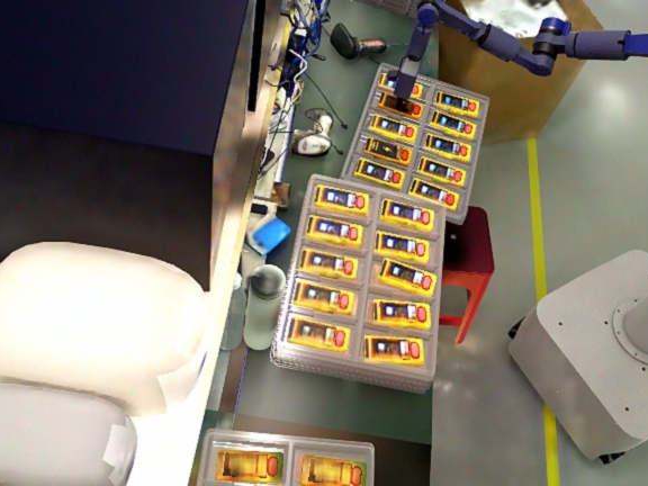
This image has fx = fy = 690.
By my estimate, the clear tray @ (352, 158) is 1.86 m from the camera.
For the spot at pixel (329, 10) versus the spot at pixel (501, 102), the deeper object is the spot at pixel (501, 102).
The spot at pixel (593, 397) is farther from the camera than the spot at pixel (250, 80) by 0.86 m.
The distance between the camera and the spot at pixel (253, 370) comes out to 1.51 m.
